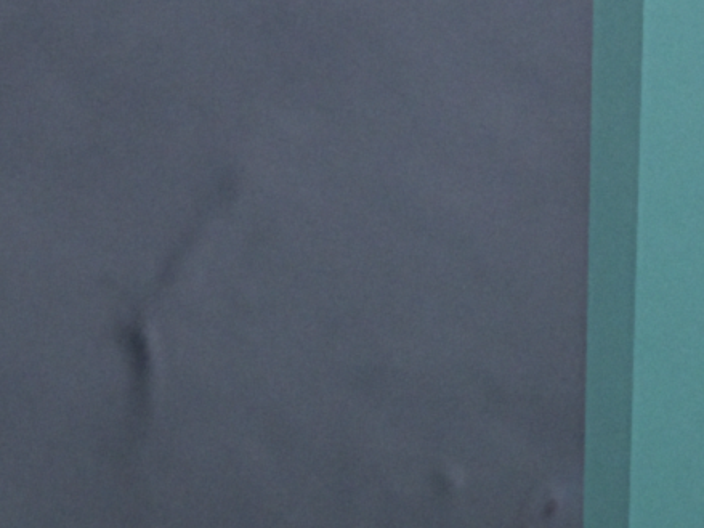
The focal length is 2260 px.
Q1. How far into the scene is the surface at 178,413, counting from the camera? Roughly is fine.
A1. 0.21 m

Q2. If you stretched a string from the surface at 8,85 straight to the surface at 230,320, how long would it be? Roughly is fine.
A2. 0.03 m

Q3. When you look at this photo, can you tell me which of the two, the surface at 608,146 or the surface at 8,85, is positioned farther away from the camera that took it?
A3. The surface at 8,85

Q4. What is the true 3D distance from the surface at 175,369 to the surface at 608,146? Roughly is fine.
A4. 0.11 m

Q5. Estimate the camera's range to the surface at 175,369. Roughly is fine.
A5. 0.20 m

